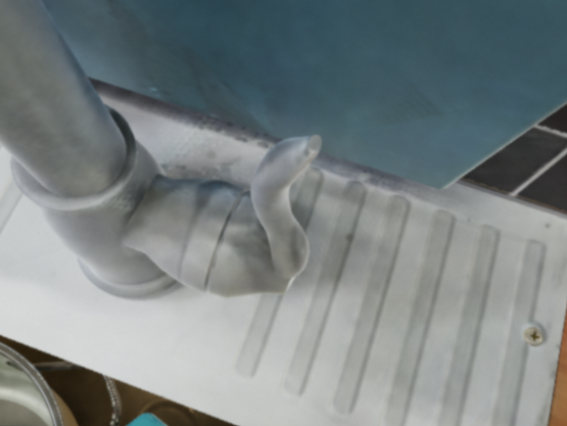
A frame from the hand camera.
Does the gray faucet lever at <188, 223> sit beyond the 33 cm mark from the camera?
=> No
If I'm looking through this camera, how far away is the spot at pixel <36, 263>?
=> 19.6 cm
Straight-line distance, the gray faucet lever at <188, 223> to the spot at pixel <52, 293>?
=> 8.6 cm
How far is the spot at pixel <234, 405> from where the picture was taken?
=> 18.2 cm
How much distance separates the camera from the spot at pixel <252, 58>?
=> 12.0 cm
